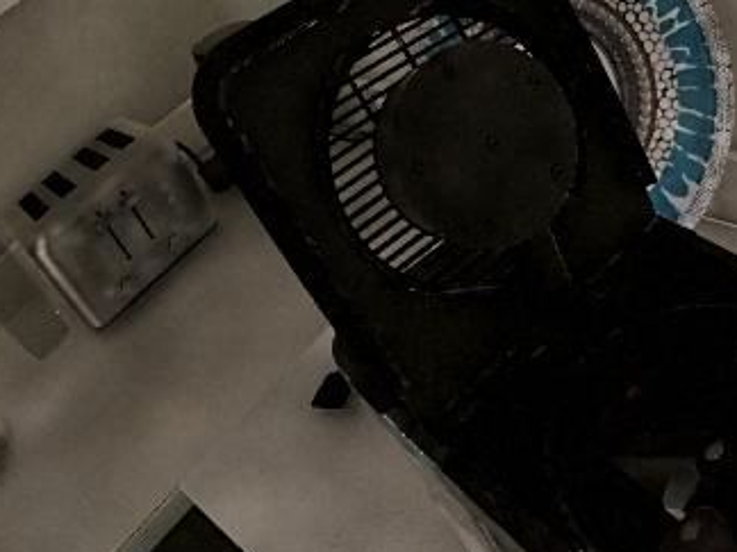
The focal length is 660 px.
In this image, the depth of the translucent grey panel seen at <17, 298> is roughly 37.1 inches.
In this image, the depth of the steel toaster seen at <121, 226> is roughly 38.2 inches.
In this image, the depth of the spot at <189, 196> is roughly 40.9 inches.
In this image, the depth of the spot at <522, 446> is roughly 11.2 inches.
